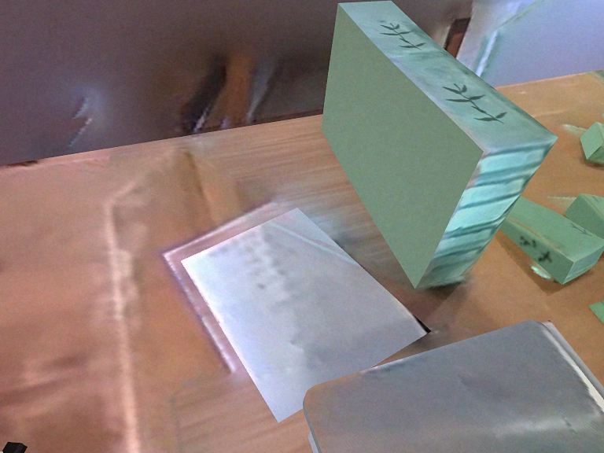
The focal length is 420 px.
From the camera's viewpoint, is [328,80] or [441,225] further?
[328,80]

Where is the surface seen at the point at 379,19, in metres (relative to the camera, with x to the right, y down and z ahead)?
(0.075, -0.200, 0.410)

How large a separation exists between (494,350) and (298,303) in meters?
0.155

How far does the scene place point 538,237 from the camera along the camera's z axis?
1.337 ft

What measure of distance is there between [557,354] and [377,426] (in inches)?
5.40

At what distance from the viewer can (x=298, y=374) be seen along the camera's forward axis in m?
0.322

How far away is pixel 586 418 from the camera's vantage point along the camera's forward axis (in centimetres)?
25.7

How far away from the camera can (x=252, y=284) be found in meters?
0.373

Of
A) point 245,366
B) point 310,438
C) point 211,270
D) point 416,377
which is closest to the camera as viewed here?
point 416,377

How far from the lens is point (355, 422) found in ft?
0.802

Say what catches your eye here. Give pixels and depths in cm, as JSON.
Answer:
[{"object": "pale grey sheet", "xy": [314, 311], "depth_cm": 36.0}]

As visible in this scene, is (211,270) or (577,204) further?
(577,204)

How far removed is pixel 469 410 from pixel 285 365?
0.135 metres

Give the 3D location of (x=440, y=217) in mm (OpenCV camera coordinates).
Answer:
(106, -7, 325)

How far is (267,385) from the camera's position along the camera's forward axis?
31.4cm

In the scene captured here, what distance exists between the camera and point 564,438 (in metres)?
0.247

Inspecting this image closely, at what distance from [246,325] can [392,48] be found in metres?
0.267

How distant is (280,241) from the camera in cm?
40.9
